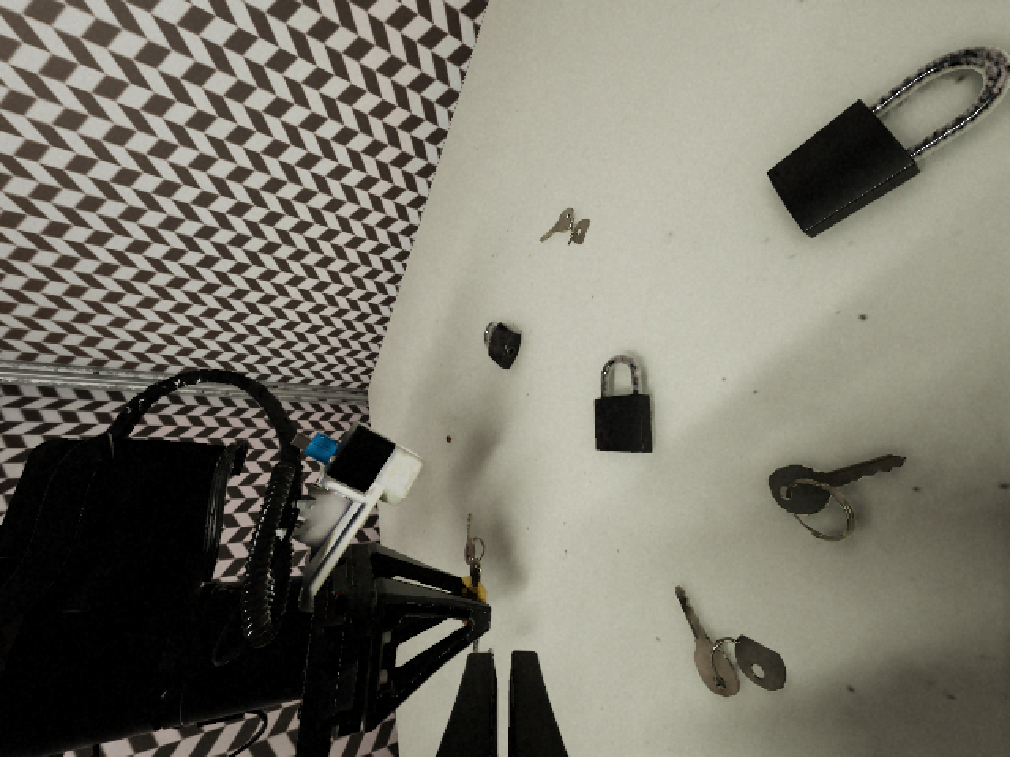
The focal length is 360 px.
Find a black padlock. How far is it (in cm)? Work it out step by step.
Pixel: (622, 431)
Opposite edges: (620, 355), (624, 452)
Apparent size = sqrt((624 - 620)^2 + (452 - 355)^2) = 97 px
Real size: about 5.1 cm
Distance from the camera = focal length * real size / apparent size = 360 * 5.1 / 97 = 18.9 cm
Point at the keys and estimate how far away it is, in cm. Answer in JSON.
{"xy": [562, 221], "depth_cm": 25.8}
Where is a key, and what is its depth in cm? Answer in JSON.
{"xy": [815, 495], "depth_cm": 12.3}
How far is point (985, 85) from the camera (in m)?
0.096
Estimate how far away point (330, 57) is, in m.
0.448
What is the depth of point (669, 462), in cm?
17.2
